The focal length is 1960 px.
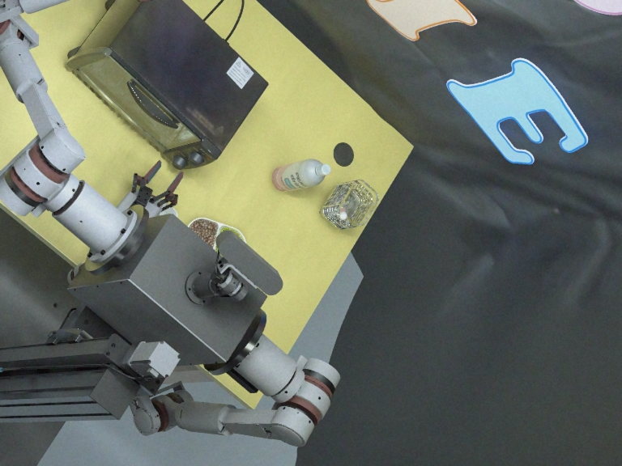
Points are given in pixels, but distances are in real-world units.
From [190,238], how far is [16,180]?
358mm

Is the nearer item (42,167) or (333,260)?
(42,167)

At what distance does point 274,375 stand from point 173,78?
74.9cm

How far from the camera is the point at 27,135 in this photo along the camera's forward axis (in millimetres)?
4336

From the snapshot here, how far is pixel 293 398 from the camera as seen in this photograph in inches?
158.14

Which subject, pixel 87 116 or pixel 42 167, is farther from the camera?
pixel 87 116

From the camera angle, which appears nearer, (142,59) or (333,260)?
(142,59)

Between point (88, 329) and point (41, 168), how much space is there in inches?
16.74

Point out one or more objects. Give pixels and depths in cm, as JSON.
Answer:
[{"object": "black toaster oven", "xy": [183, 85], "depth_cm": 432.4}, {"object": "black round disc", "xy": [347, 155], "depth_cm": 479.1}, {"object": "bottle", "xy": [283, 182], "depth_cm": 462.1}, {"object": "silver wire basket", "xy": [333, 206], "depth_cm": 473.9}]

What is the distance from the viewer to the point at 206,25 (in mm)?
4370

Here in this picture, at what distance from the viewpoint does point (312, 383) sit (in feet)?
13.239

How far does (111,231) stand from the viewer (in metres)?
3.803

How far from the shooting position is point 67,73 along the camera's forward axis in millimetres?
4404

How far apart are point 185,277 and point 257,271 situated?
176 millimetres

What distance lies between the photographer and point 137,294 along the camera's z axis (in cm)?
379.7

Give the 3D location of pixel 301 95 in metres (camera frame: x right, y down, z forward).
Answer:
(-0.023, -0.334, 4.738)

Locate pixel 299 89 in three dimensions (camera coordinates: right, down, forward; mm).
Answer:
(-28, -347, 4736)

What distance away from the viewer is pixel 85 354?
12.640 feet
